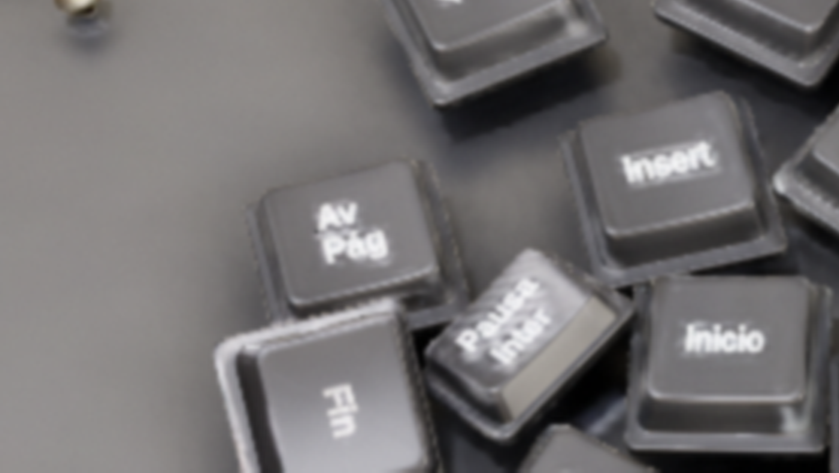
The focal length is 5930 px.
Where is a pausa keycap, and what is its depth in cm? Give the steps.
Position in the image: (525, 313)
Endpoints: (451, 415), (590, 276)
Span in pixels = √((590 - 451)² + (415 - 276)²) = 197 px
Physical span ≈ 1.8 cm
Depth = focal length · physical span / span in pixels = 5930 · 1.8 / 197 = 54.2 cm
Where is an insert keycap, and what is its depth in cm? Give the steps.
Position in the image: (701, 153)
Endpoints: (576, 216), (765, 168)
Span in pixels = √((765 - 576)² + (216 - 168)²) = 195 px
Physical span ≈ 1.8 cm
Depth = focal length · physical span / span in pixels = 5930 · 1.8 / 195 = 54.7 cm
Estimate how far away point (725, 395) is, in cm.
52.7
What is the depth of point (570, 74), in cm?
55.9
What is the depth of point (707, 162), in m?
0.54
